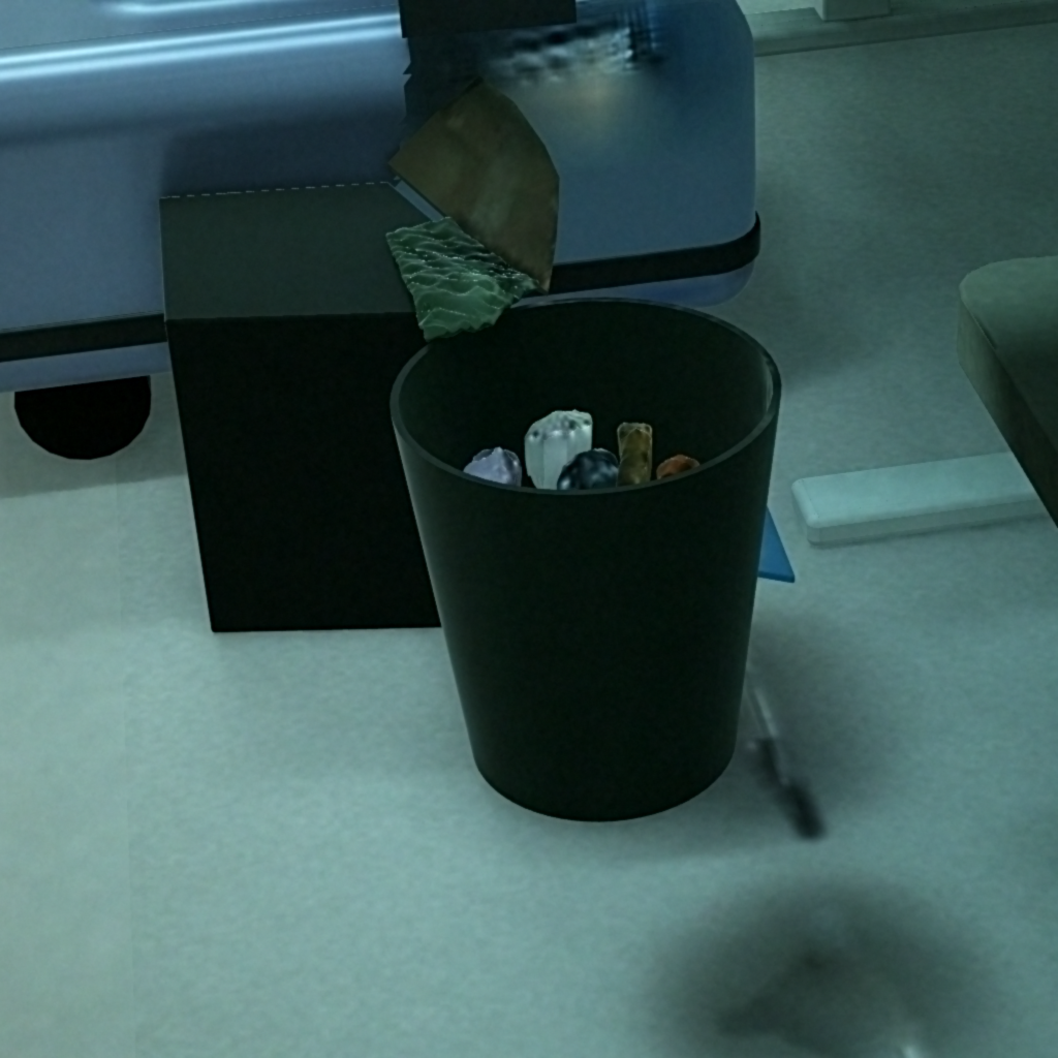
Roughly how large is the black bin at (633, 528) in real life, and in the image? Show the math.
Physical size ≈ 37.4 cm
Edge pixels: (532, 810), (598, 297)
Size in pixels = √((598 - 532)² + (810 - 297)²) = 517 px
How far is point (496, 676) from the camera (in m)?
1.837
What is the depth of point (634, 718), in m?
1.833
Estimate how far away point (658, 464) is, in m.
1.966
